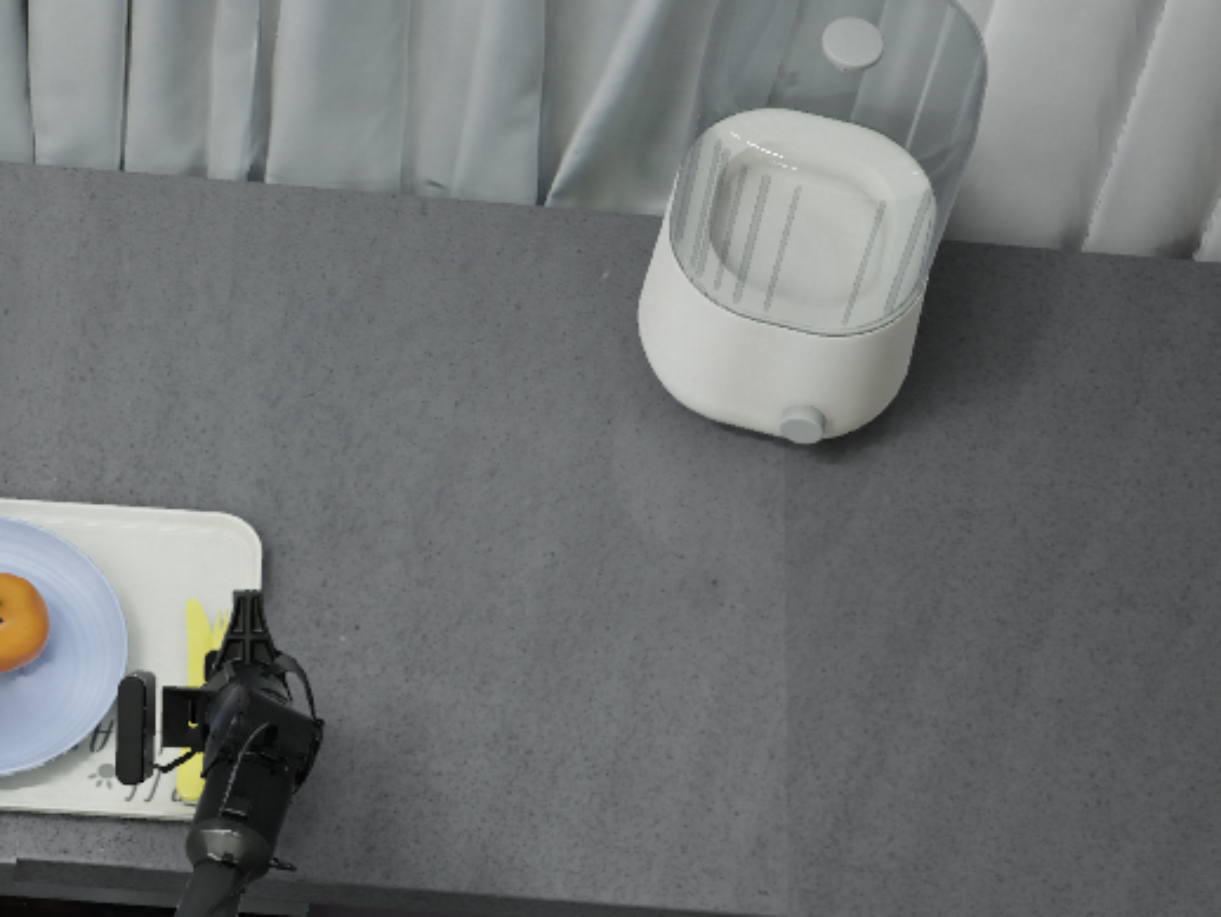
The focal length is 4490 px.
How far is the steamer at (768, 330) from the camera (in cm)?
338.0
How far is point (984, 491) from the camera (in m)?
3.419
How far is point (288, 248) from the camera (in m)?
3.489
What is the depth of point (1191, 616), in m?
3.373
